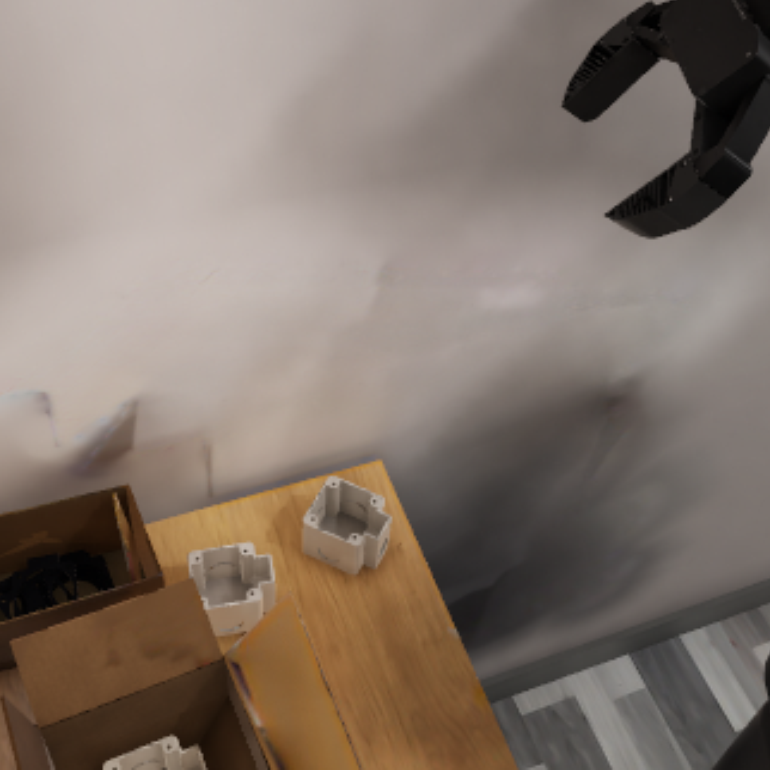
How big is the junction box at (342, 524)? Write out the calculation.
Real size ≈ 7.6 cm
Edges: (308, 510), (387, 544)
Size in pixels = √((387 − 308)² + (544 − 510)²) = 86 px
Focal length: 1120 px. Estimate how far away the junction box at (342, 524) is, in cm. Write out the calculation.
Distance from the camera = focal length × real size ÷ size in pixels = 1120 × 7.6 ÷ 86 = 99.0 cm
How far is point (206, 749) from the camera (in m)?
0.88
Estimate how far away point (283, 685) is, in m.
0.78
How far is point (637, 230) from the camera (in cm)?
65.3
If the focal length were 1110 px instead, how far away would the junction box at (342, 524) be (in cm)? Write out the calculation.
Distance from the camera = focal length × real size ÷ size in pixels = 1110 × 7.6 ÷ 86 = 98.1 cm
